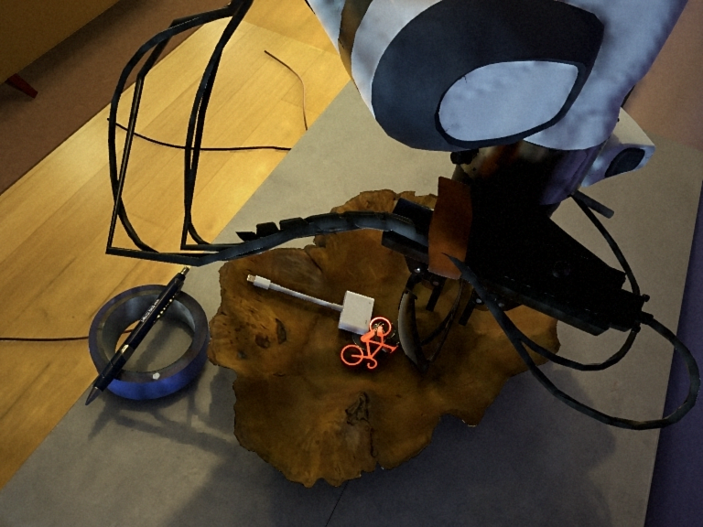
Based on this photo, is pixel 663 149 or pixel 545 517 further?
pixel 663 149

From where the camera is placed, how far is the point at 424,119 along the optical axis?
0.907 feet

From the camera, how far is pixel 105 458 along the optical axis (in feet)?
1.527

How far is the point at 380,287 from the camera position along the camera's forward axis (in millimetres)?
576

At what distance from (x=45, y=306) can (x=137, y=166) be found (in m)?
0.480

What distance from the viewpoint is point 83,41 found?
1.973 m

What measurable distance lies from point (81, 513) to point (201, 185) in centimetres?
130.3

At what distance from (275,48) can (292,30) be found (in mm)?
126

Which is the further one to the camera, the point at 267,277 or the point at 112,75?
the point at 112,75

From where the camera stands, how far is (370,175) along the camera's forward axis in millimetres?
683

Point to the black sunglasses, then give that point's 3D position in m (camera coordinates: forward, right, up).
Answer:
(405,322), at (0.521, 0.046, -0.050)

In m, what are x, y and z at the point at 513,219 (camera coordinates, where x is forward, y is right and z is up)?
(0.368, 0.097, 0.027)

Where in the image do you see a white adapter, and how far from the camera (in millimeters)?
(357, 303), 547 millimeters

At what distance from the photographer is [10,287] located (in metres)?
1.406

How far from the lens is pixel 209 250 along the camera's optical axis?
1.349 ft

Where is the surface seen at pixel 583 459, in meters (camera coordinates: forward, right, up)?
(0.508, 0.193, -0.163)

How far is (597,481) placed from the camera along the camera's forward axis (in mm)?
498

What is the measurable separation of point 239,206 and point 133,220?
27.2cm

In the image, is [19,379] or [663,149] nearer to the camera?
[663,149]

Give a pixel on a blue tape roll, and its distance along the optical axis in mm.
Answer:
(141, 382), 479 mm

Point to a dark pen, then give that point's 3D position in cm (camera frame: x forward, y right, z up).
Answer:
[129,344], at (48.6, -17.7, -6.5)
